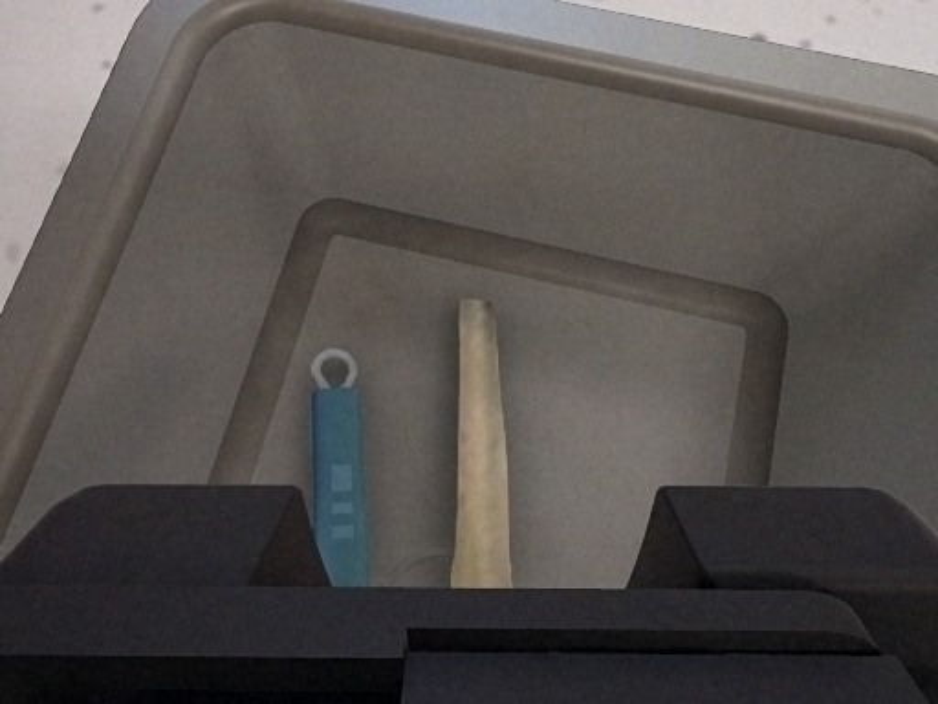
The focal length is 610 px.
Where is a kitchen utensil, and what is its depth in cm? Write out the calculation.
Pixel: (343, 561)
Opposite edges: (311, 469), (362, 466)
Span in pixels = sqrt((362 - 311)^2 + (469 - 466)^2) = 51 px
True span: about 1.3 cm
Distance from the camera = focal length * true span / span in pixels = 610 * 1.3 / 51 = 15.5 cm
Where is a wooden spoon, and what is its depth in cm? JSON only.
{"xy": [473, 499], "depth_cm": 15.3}
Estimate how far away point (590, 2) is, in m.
0.128
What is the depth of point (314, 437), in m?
0.161
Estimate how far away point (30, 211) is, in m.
0.118
